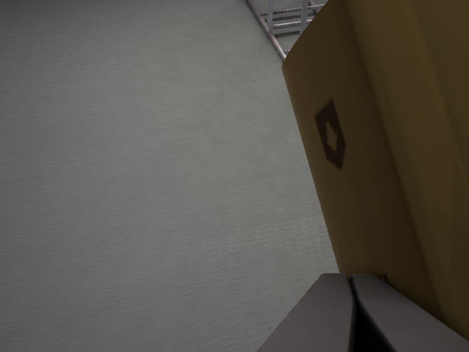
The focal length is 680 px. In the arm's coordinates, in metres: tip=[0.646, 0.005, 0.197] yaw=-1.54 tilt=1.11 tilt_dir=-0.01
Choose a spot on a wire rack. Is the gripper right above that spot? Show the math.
Wire rack: pixel (302, 24)
Where the gripper would land: below the picture
Error right in the picture ≈ 0.003 m
Error up in the picture ≈ 0.205 m
Picture right, in the arm's axes = (cos(yaw), sin(yaw)) = (cos(-1.54), sin(-1.54)) = (0.031, -1.000)
Picture up, in the arm's axes = (-sin(yaw), cos(yaw)) = (1.000, 0.031)
Move = error right · picture right + error up · picture up = 0.003 · (0.031, -1.000) + 0.205 · (1.000, 0.031) = (0.205, 0.003) m
Goal = tip + move = (0.646, 0.005) + (0.205, 0.003) = (0.851, 0.008) m
Length of the move = √(0.205² + 0.003²) = 0.205 m
Lined up (within 0.02 m)? 0.205 ≥ 0.02, so no
